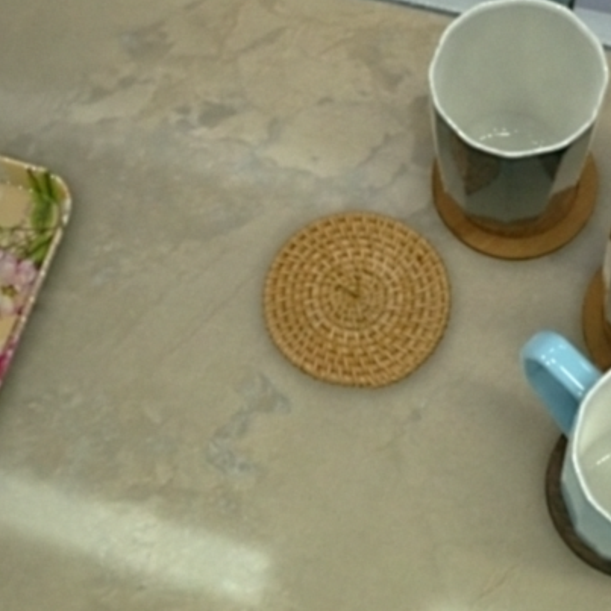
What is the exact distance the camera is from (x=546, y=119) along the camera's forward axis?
2.079 feet

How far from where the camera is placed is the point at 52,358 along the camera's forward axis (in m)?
0.650

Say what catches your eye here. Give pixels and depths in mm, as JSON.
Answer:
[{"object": "gray cup", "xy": [546, 97], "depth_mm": 619}]

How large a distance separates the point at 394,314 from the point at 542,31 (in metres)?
0.163

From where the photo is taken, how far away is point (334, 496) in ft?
1.995

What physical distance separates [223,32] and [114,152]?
9.7cm

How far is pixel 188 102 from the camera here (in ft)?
2.275

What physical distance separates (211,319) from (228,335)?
0.53 inches

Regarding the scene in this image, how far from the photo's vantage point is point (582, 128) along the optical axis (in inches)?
20.86

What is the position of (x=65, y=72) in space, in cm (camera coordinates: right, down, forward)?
(-13.9, -13.6, 70.9)

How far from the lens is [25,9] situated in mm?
726

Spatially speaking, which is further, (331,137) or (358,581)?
(331,137)

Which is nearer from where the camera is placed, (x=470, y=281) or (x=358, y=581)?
(x=358, y=581)

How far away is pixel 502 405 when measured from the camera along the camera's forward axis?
61.4 cm

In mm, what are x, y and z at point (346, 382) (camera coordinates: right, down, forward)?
(21, 40, 621)

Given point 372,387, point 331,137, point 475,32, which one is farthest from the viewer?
point 331,137

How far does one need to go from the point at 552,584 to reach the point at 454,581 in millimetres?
48

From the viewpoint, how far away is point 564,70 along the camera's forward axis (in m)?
0.587
